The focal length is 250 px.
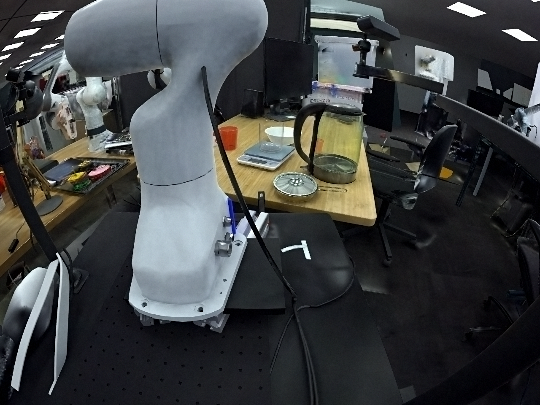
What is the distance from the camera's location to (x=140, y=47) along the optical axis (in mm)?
198

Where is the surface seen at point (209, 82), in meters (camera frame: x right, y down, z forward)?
(-0.067, -0.133, 0.245)

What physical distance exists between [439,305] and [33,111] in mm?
2232

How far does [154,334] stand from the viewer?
11.68 inches

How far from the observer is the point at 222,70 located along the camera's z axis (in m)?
0.249

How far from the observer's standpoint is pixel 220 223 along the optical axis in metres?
0.338

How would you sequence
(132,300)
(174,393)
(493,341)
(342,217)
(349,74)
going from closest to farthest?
(174,393) < (132,300) < (342,217) < (493,341) < (349,74)

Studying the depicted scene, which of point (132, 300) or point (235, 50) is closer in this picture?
point (235, 50)

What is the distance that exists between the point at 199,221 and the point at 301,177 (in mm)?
447

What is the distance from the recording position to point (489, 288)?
46.19 inches

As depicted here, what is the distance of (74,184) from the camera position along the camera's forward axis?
0.798 m

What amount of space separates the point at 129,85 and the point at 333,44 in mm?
1935

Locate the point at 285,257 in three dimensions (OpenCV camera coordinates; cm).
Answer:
(3.0, 10.5, 46.7)

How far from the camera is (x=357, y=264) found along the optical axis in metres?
1.449

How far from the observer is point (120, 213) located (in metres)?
0.578

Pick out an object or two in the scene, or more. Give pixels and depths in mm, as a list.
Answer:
- black box (248,106): 1389 mm
- glass kettle (345,149): 677 mm
- desk lamp (44,209): 677 mm
- kitchen scale (260,158): 839 mm
- black chair (385,184): 1358 mm
- black monitor (295,66): 1267 mm

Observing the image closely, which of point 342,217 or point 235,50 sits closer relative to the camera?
point 235,50

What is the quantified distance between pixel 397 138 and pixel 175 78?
5.125ft
